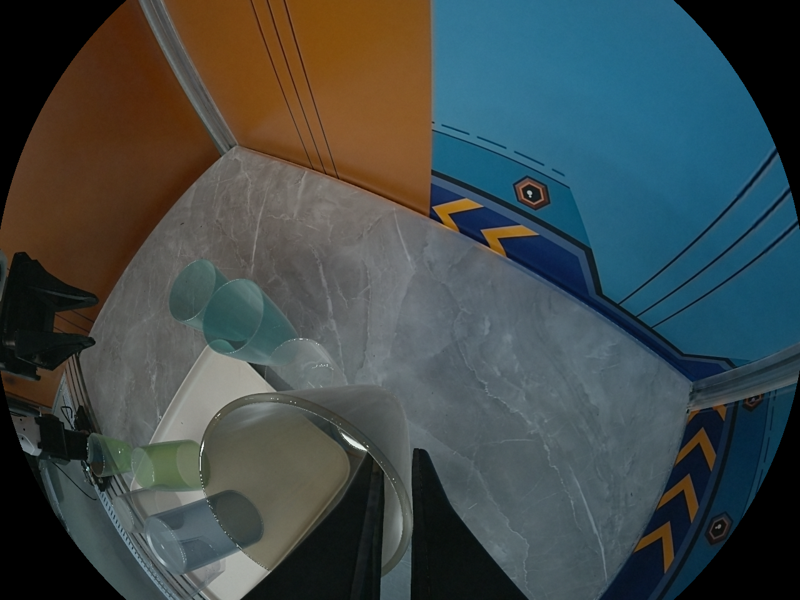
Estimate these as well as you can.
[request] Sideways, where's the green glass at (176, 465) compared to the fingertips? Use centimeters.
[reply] Left: 27.3 cm
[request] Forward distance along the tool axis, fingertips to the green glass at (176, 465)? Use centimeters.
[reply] 6.6 cm
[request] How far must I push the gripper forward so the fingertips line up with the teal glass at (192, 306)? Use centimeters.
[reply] 19.9 cm
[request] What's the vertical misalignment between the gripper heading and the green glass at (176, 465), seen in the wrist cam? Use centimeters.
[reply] Down: 17.4 cm
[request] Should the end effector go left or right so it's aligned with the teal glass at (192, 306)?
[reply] Left
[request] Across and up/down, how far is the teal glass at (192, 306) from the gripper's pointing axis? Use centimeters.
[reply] Left: 27.6 cm, then down: 1.7 cm
